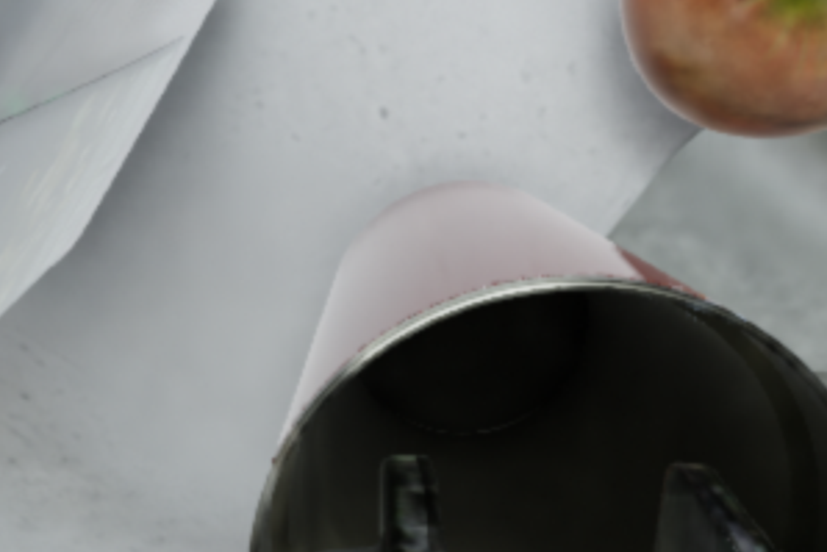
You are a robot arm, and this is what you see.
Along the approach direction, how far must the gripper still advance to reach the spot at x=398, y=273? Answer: 0.017m.
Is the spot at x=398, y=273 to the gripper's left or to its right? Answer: Left.
